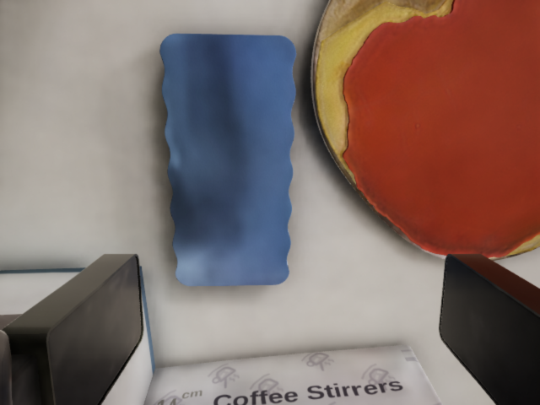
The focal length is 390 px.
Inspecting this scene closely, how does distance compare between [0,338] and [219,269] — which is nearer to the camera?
[0,338]

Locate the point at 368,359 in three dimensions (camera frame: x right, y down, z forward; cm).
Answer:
(5.2, 8.3, 20.6)

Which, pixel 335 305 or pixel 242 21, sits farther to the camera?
pixel 335 305

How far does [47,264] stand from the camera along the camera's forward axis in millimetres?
191

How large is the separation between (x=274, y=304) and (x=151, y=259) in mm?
68

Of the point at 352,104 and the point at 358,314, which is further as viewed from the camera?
the point at 358,314

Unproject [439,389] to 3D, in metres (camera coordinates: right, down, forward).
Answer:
(0.100, 0.111, 0.229)

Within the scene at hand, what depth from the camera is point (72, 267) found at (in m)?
0.19

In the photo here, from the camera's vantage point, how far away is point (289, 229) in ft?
0.63

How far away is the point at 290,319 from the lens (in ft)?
0.68

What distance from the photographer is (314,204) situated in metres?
0.19

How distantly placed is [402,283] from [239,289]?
0.284 feet

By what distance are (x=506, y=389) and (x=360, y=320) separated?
0.15 metres

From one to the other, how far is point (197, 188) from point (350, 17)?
93 mm

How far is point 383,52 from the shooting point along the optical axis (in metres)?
0.16

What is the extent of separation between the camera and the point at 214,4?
0.16 metres

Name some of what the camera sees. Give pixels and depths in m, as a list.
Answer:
- blue board eraser [240,79]: 0.149 m

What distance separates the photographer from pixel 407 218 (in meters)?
0.18
